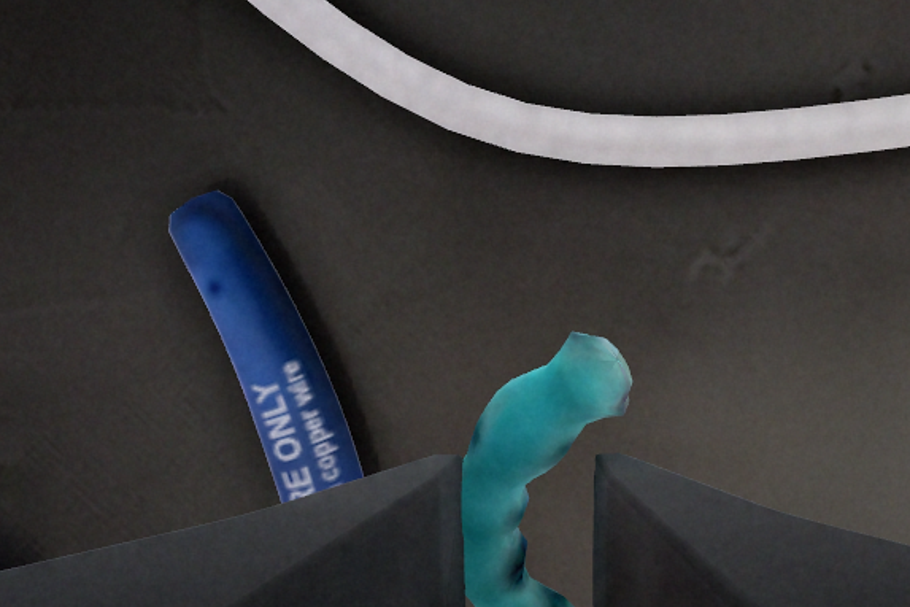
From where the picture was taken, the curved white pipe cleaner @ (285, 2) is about 0.123 m away.
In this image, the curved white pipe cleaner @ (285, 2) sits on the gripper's left.
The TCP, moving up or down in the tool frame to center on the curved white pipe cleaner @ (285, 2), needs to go 0.045 m up.
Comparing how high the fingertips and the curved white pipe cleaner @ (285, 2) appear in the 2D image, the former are lower.
